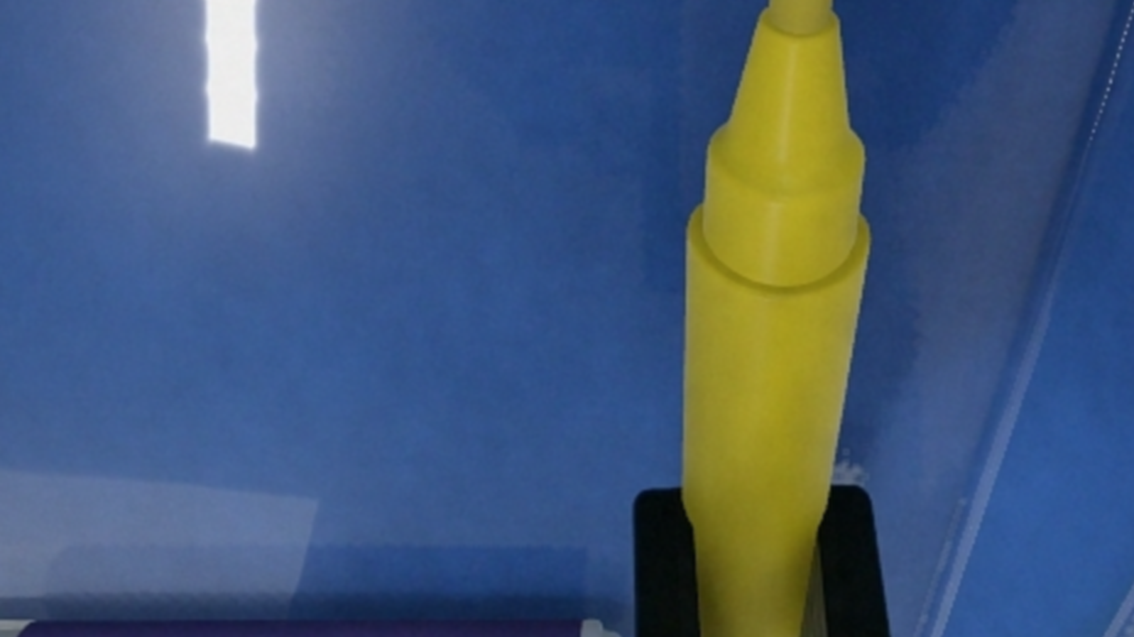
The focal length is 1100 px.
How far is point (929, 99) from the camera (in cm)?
11.6
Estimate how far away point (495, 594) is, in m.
0.185
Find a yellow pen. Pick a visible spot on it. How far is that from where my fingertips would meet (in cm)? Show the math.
Where the fingertips would meet: pixel (748, 537), depth: about 12.8 cm
Yellow pen: pixel (775, 344), depth: about 9.1 cm
Ahead = object depth - fingertip depth = 9.1 - 12.8 = -3.7 cm
Right of the fingertips: about -0.1 cm
Down from the fingertips: about -2.2 cm
Distance = sqrt(ahead^2 + right^2 + down^2) = sqrt((-3.7)^2 + (-0.1)^2 + (-2.2)^2) = 4.3 cm
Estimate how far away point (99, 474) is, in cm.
16.2
